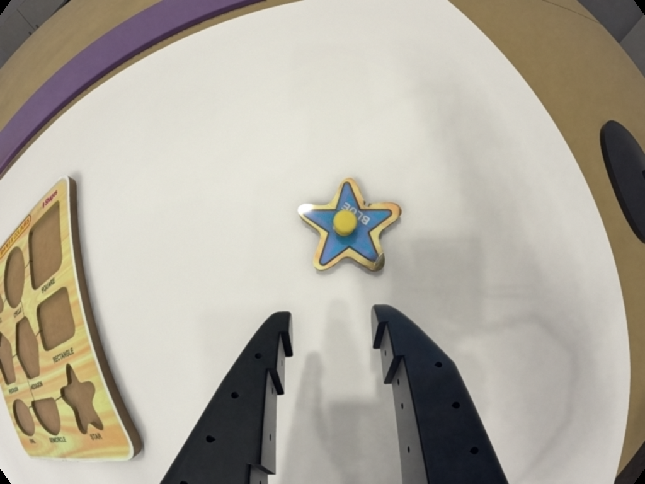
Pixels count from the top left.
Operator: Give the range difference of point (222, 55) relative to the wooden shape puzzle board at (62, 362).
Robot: 4.8 centimeters
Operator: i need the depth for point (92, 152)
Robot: 13.4 centimeters
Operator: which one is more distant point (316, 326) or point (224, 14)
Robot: Point (224, 14)
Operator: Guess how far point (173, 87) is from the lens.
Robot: 14.2 centimeters
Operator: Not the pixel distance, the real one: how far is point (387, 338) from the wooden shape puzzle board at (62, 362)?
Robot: 18.4 centimeters
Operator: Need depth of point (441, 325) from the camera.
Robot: 10.9 centimeters
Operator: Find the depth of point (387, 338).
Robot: 5.8 centimeters
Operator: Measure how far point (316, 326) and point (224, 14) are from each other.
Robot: 28.6 centimeters
